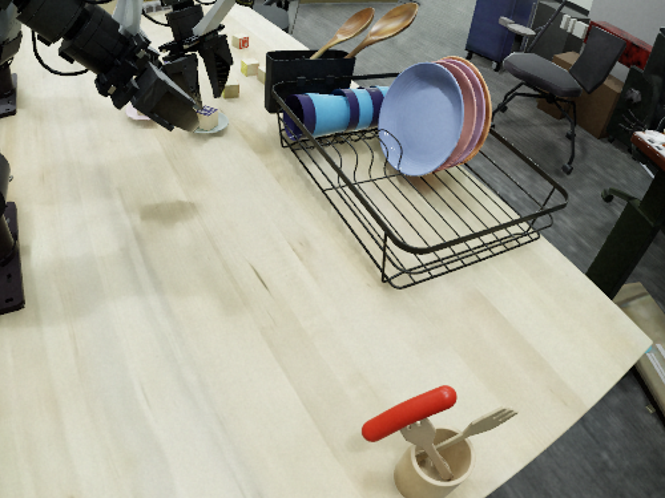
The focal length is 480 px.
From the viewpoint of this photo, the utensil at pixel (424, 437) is 37 centimeters away.
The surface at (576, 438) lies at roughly 136 centimeters from the camera.
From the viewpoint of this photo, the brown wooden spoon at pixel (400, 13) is 75 centimeters away.
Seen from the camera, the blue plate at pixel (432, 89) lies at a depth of 70 centimeters.
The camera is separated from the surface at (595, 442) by 135 centimeters.
